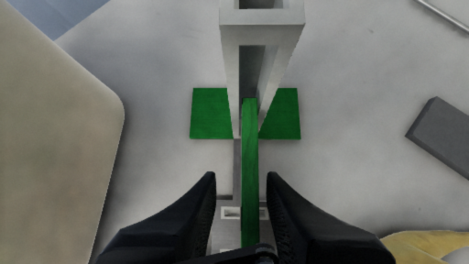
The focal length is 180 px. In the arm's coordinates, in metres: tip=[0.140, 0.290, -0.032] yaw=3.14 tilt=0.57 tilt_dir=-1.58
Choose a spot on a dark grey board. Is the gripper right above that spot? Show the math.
Dark grey board: pixel (437, 126)
Spot straight below the gripper: (240, 183)
Error right in the image ≈ 0.225 m
Error up in the image ≈ 0.064 m
Image right, in the arm's axes = (cos(yaw), sin(yaw)) = (cos(3.14), sin(3.14)) = (-1.000, 0.002)
Image up, in the arm's axes = (-sin(yaw), cos(yaw)) = (-0.002, -1.000)
Move = error right × image right + error up × image up = 0.225 × (-1.000, 0.002) + 0.064 × (-0.002, -1.000) = (-0.225, -0.064) m
Target = tip + move = (0.140, 0.290) + (-0.225, -0.064) = (-0.085, 0.226) m
Distance to move = √((-0.225)² + (-0.064)²) = 0.234 m
Lined up (within 0.02 m)? 0.234 ≥ 0.02, so no
